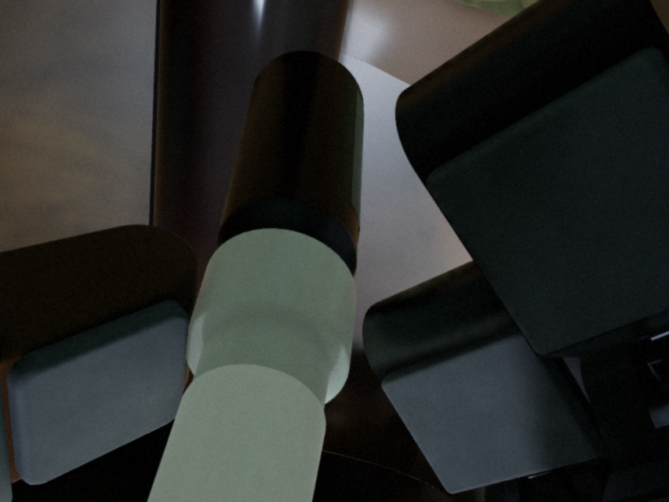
Compared with the small bottle @ (277, 311), is the point at (259, 162) farther from the camera?
Answer:
Yes.
Now find how far the small bottle @ (277, 311) is from the point at (625, 201). No need to be exact.
Answer:
2 inches.
Is the gap between the camera and the point at (656, 225) smaller than 5 inches?
Answer:
Yes.
Measure how much further back the point at (192, 412) is relative to the point at (584, 146). No need to be exact.
Answer:
1 inch.
